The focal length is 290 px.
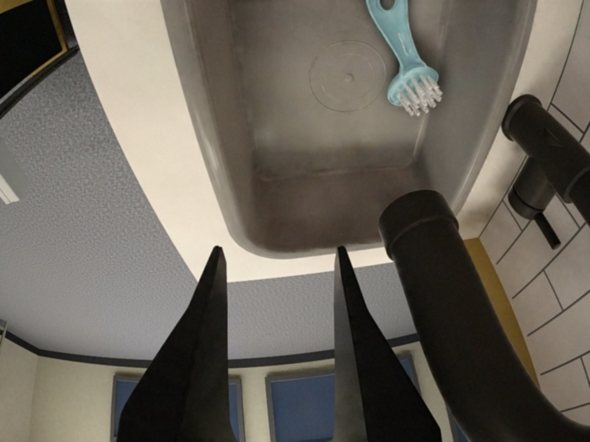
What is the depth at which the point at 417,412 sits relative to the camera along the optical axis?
0.07 metres

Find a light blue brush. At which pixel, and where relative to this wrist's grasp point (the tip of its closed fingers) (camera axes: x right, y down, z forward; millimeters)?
(412, 76), offset (86, -112, 58)

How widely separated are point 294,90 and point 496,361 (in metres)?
0.20

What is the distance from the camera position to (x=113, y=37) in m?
0.10

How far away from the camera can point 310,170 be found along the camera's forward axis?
0.25m

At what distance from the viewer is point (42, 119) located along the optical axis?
0.67 metres

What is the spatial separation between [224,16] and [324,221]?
6.58 inches

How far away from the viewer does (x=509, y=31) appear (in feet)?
0.34

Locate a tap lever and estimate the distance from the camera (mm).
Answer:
(542, 220), 140 mm

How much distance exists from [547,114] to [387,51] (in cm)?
11.5

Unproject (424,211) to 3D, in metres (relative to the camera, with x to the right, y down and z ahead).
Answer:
(0.039, -0.003, 0.082)

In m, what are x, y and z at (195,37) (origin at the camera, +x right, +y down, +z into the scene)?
(-0.041, -0.076, 0.101)

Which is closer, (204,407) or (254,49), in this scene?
(204,407)

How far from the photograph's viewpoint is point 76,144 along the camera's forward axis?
774 mm

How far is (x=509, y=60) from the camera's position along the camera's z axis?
11.4cm

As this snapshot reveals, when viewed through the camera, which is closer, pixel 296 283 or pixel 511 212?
pixel 511 212

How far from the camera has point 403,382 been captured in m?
0.07

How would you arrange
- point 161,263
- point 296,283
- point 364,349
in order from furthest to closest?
point 296,283 → point 161,263 → point 364,349

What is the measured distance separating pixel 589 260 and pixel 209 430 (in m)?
0.23
